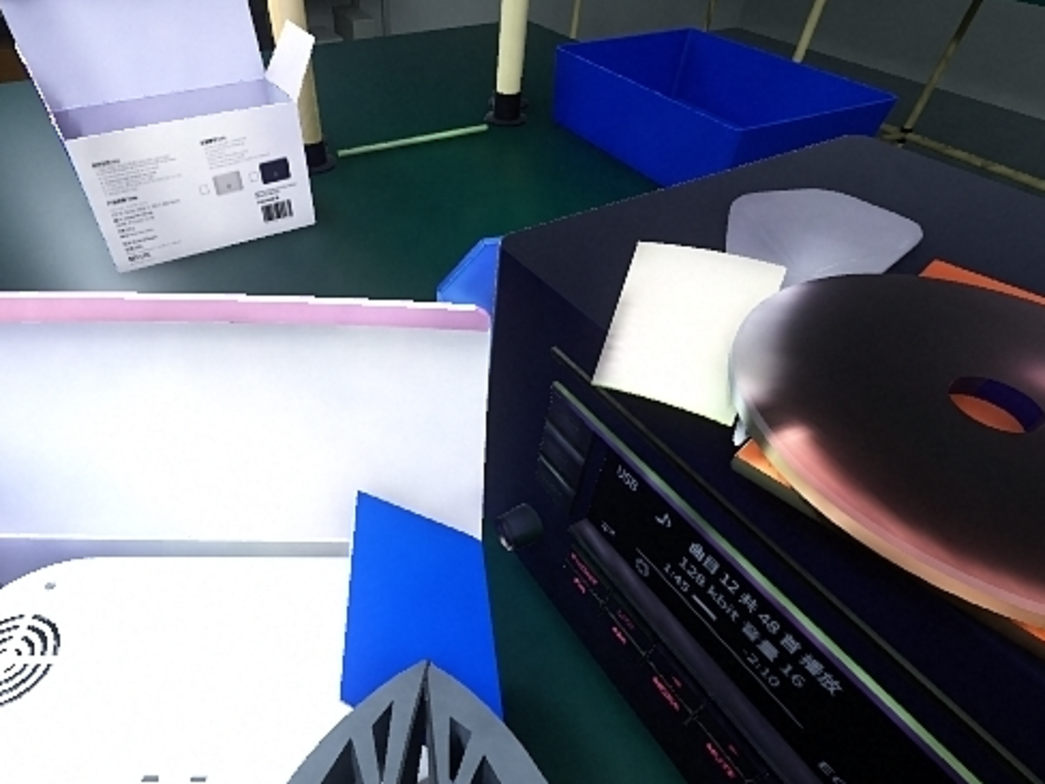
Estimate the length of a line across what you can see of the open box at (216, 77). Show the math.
Physical span: about 20.6 cm
Endpoints: (51, 120), (310, 54)
Span in pixels = sqrt((310 - 51)^2 + (120 - 54)^2) = 267 px
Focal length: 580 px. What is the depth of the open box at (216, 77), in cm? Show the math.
Depth = focal length * physical span / span in pixels = 580 * 20.6 / 267 = 44.7 cm
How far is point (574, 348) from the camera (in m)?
0.183
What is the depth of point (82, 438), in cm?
16.5
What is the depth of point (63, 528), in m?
0.180
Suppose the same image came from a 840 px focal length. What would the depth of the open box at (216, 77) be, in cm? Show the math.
Depth = focal length * physical span / span in pixels = 840 * 20.6 / 267 = 64.8 cm
